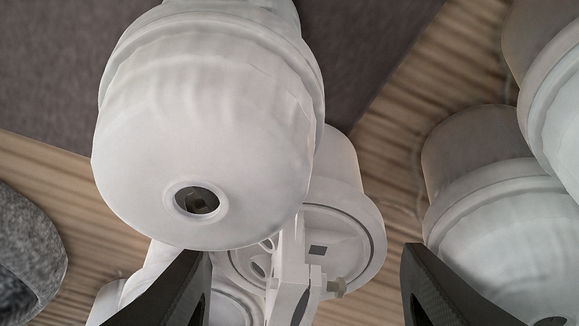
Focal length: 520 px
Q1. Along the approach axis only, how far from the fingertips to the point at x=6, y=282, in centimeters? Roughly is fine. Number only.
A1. 4

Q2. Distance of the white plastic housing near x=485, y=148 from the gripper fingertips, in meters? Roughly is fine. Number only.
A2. 0.06

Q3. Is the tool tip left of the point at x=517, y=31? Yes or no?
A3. Yes.

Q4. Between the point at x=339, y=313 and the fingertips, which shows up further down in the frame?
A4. The point at x=339, y=313.

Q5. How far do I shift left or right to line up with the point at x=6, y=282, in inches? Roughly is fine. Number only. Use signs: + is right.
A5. -5

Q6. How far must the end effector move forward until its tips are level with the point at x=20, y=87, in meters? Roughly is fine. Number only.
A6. 0.03

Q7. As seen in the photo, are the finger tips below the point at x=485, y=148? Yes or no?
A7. Yes.

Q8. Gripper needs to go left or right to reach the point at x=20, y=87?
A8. left

